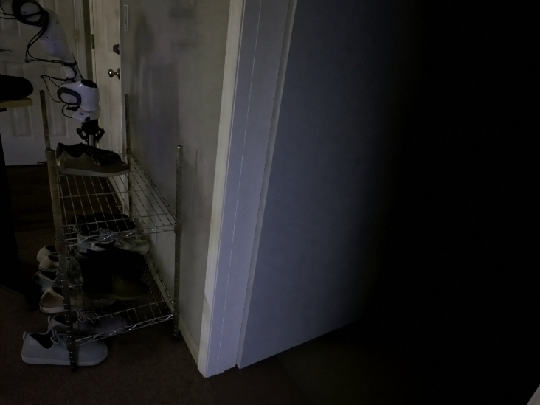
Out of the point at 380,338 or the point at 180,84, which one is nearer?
the point at 180,84

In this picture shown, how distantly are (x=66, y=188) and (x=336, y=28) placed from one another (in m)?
2.51

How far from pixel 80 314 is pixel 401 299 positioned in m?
1.68

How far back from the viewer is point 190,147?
1318 millimetres

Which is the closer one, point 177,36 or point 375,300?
point 177,36

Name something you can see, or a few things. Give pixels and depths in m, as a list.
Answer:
- olive shoe [108,287]: 1.536 m
- grey sneaker [54,344]: 1.376 m
- shoe rack [50,159]: 1.030 m
- dark shoe [9,91]: 1.279 m

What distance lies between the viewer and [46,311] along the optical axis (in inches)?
63.85

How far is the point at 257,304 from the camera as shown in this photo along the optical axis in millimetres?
1369

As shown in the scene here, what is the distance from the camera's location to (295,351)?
5.351 ft

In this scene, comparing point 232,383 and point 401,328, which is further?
point 401,328

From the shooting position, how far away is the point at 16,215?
232.7cm

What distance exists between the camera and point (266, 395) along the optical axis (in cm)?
141.1

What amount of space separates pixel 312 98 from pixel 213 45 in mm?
335

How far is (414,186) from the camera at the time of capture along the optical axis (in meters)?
2.02

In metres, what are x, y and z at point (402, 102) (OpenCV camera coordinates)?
(0.493, -0.370, 1.317)

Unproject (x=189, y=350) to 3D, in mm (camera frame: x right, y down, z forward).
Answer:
(-345, 637, 1551)

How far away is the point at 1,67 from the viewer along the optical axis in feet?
8.80

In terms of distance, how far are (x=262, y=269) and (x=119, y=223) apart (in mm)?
1081
